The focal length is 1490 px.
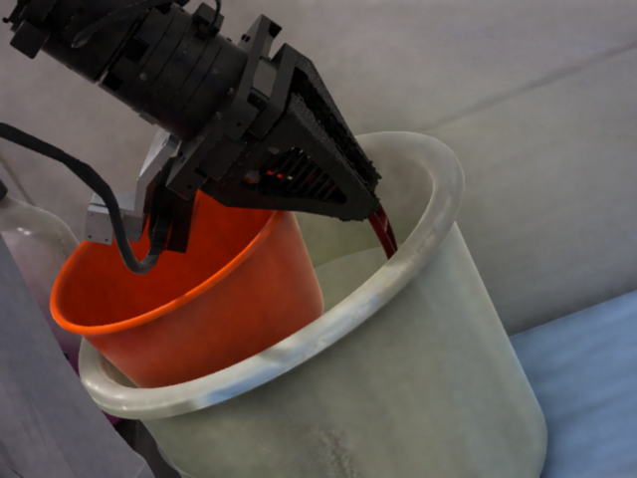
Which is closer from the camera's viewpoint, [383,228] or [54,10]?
[54,10]

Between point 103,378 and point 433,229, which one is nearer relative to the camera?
point 433,229

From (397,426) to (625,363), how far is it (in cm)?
19.4

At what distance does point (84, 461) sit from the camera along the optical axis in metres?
0.49

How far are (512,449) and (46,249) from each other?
30.1 centimetres

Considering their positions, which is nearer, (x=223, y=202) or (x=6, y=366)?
(x=6, y=366)

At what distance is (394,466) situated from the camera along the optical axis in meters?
0.78

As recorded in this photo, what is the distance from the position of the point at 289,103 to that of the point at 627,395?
0.29 meters

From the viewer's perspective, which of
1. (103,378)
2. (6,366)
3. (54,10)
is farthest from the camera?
(103,378)

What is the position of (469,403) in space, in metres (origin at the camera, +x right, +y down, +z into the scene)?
(0.081, 0.089, 0.801)

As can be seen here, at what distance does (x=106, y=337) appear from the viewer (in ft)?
2.55

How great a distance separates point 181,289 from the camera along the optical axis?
0.90 m

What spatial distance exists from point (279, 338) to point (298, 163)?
0.319ft

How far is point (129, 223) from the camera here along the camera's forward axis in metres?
0.80

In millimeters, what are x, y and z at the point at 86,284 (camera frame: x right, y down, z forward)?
(-134, 26, 858)

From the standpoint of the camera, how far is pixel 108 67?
73.3 centimetres

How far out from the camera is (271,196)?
30.20 inches

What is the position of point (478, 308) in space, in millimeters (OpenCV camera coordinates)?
(88, 38, 820)

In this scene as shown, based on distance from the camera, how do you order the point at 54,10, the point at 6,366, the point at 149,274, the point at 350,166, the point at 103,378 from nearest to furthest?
1. the point at 6,366
2. the point at 54,10
3. the point at 350,166
4. the point at 103,378
5. the point at 149,274

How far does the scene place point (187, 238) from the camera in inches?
31.76

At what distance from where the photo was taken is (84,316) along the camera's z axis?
84.2 cm

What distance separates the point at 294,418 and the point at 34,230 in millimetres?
230

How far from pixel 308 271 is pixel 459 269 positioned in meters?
0.08
